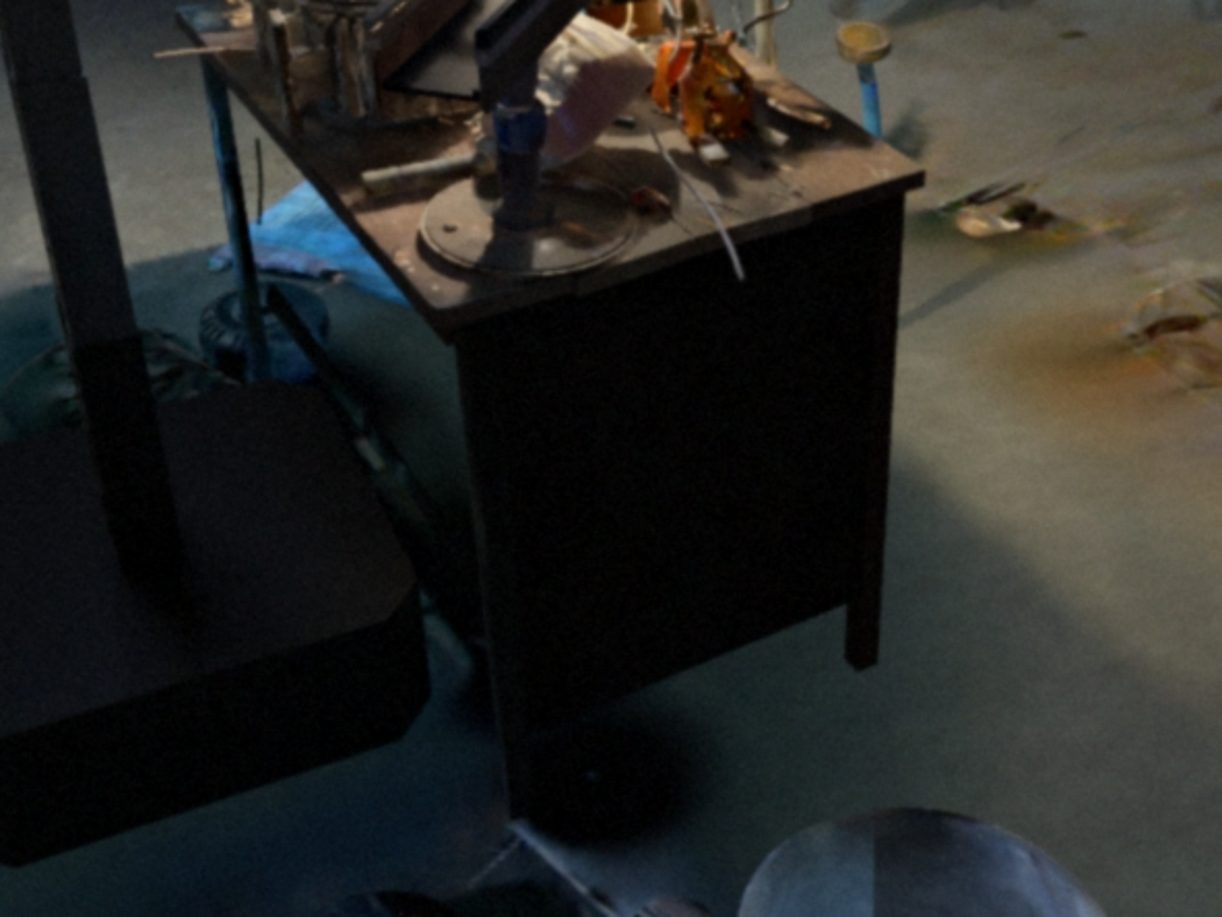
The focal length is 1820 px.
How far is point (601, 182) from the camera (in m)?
2.14
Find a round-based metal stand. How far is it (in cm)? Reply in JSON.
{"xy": [477, 236], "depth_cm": 200.8}
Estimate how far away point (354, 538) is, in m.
2.43
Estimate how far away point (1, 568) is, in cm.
236.8
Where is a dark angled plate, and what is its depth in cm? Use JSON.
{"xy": [488, 3], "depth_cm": 194.0}
